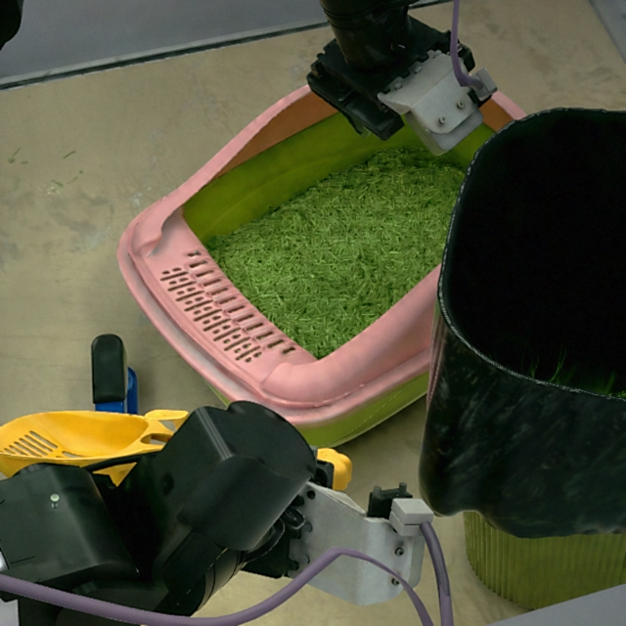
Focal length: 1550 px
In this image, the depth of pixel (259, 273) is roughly 136cm.
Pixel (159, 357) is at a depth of 133cm.
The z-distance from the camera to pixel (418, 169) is 143cm.
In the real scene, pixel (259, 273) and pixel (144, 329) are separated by 11cm, point to point.
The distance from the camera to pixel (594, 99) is 152cm.
